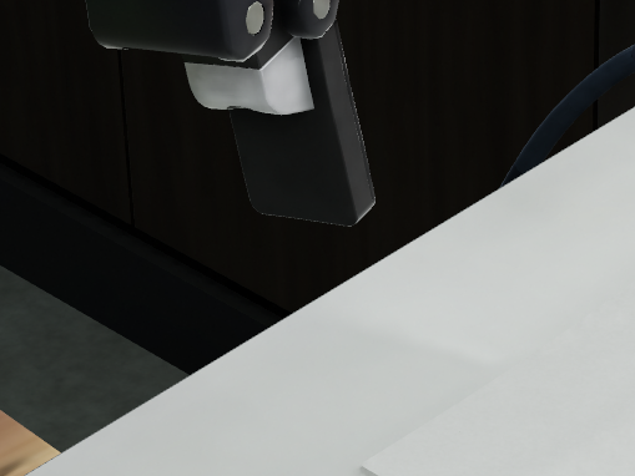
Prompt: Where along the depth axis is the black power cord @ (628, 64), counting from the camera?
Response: 1.2 m

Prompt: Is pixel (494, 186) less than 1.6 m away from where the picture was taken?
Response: no

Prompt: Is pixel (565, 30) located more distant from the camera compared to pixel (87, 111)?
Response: no

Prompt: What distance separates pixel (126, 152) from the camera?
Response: 2.4 m

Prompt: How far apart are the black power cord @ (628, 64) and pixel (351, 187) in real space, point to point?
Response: 0.6 m

